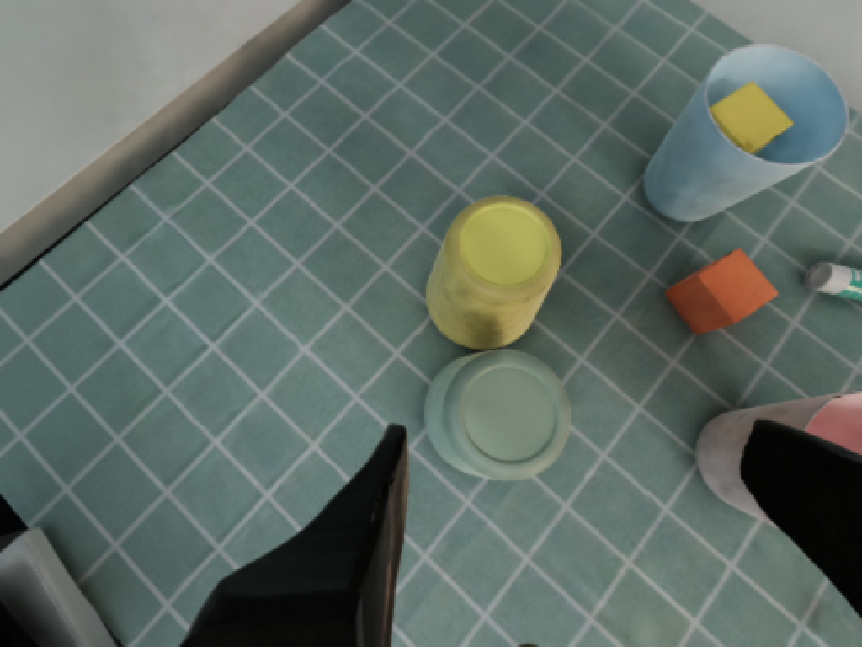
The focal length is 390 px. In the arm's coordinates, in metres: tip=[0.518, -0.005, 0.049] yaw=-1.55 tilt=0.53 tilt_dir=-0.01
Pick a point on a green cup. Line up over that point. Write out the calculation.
Green cup: at (494, 411)
Spot straight below the gripper: (534, 438)
Gap right in the picture ~ -0.017 m
Gap up in the picture ~ 0.011 m
Picture right, in the arm's axes = (cos(yaw), sin(yaw)) = (cos(-1.55), sin(-1.55)) = (0.021, -1.000)
Picture up, in the arm's axes = (-sin(yaw), cos(yaw)) = (1.000, 0.021)
Move = gap right * picture right + gap up * picture up = -0.017 * (0.021, -1.000) + 0.011 * (1.000, 0.021) = (0.011, 0.017) m
Target = tip + move = (0.518, -0.005) + (0.011, 0.017) = (0.529, 0.012) m
Distance to move = sqrt(0.011**2 + 0.017**2) = 0.02025 m
Lined up to begin with (within 0.02 m)? 0.02025 >= 0.02, so no
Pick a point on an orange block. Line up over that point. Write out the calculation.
Orange block: at (734, 290)
Spot straight below the gripper: (534, 438)
Gap right in the picture ~ 0.138 m
Gap up in the picture ~ 0.081 m
Picture right, in the arm's axes = (cos(yaw), sin(yaw)) = (cos(-1.55), sin(-1.55)) = (0.021, -1.000)
Picture up, in the arm's axes = (-sin(yaw), cos(yaw)) = (1.000, 0.021)
Move = gap right * picture right + gap up * picture up = 0.138 * (0.021, -1.000) + 0.081 * (1.000, 0.021) = (0.084, -0.136) m
Target = tip + move = (0.518, -0.005) + (0.084, -0.136) = (0.602, -0.141) m
Distance to move = sqrt(0.084**2 + (-0.136)**2) = 0.160 m
Lined up to begin with (within 0.02 m)? 0.160 >= 0.02, so no
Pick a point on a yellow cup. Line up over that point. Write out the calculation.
Yellow cup: at (475, 302)
Spot straight below the gripper: (534, 438)
Gap right in the picture ~ -0.023 m
Gap up in the picture ~ 0.063 m
Picture right, in the arm's axes = (cos(yaw), sin(yaw)) = (cos(-1.55), sin(-1.55)) = (0.021, -1.000)
Picture up, in the arm's axes = (-sin(yaw), cos(yaw)) = (1.000, 0.021)
Move = gap right * picture right + gap up * picture up = -0.023 * (0.021, -1.000) + 0.063 * (1.000, 0.021) = (0.063, 0.024) m
Target = tip + move = (0.518, -0.005) + (0.063, 0.024) = (0.581, 0.019) m
Distance to move = sqrt(0.063**2 + 0.024**2) = 0.067 m
Lined up to begin with (within 0.02 m)? 0.067 >= 0.02, so no
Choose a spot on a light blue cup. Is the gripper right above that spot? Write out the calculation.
Light blue cup: at (805, 95)
Spot straight below the gripper: (534, 438)
Gap right in the picture ~ 0.170 m
Gap up in the picture ~ 0.186 m
Picture right, in the arm's axes = (cos(yaw), sin(yaw)) = (cos(-1.55), sin(-1.55)) = (0.021, -1.000)
Picture up, in the arm's axes = (-sin(yaw), cos(yaw)) = (1.000, 0.021)
Move = gap right * picture right + gap up * picture up = 0.170 * (0.021, -1.000) + 0.186 * (1.000, 0.021) = (0.190, -0.166) m
Target = tip + move = (0.518, -0.005) + (0.190, -0.166) = (0.708, -0.171) m
Distance to move = sqrt(0.190**2 + (-0.166)**2) = 0.252 m
Lined up (within 0.02 m)? 0.252 >= 0.02, so no
